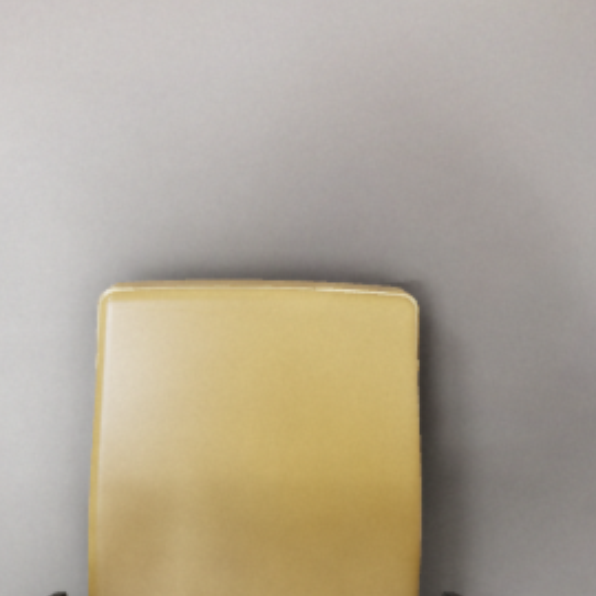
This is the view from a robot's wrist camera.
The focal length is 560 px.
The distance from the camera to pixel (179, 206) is 14.9 cm.
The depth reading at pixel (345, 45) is 14.4 cm.
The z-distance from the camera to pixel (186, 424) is 14.3 cm.
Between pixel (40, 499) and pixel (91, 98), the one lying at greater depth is pixel (40, 499).
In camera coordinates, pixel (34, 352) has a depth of 15.4 cm.
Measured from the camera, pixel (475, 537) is 17.7 cm away.
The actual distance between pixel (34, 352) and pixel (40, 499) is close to 3.9 cm.
